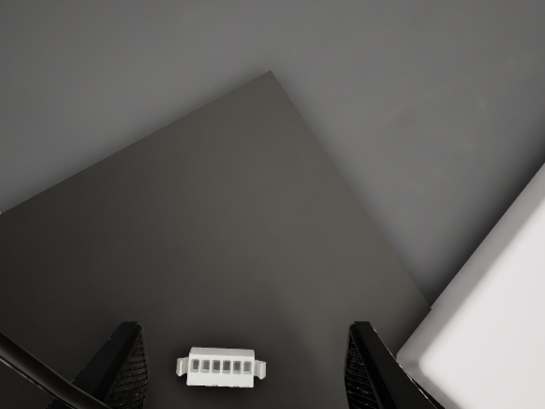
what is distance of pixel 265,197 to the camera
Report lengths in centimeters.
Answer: 18.3 cm.
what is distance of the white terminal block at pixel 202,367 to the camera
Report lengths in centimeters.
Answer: 16.0 cm.
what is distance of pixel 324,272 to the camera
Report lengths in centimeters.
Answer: 17.9 cm.
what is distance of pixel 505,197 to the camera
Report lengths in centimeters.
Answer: 20.0 cm.
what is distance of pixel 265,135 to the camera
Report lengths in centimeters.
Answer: 19.0 cm.
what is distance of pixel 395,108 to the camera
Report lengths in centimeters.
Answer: 20.5 cm.
